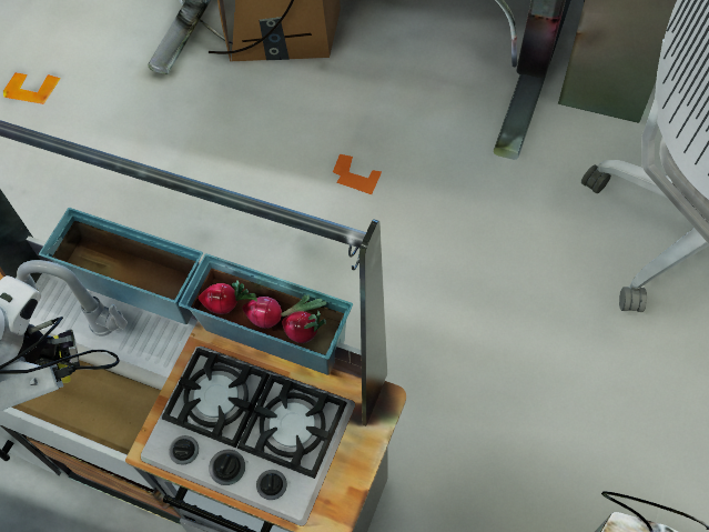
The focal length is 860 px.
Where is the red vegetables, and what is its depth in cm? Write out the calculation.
Position in the image: (304, 322)
Edge pixels: (293, 312), (313, 336)
Size in pixels = √((313 - 293)² + (336 - 312)²) = 31 px
Physical size ≈ 5.1 cm
Distance = focal length × physical size / size in pixels = 860 × 5.1 / 31 = 141.5 cm
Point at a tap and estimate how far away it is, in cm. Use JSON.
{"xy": [51, 269], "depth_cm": 136.7}
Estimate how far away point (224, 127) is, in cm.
247.1
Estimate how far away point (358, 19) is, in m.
2.621
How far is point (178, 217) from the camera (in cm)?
234.0
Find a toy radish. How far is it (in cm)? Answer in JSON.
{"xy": [218, 300], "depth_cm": 137.0}
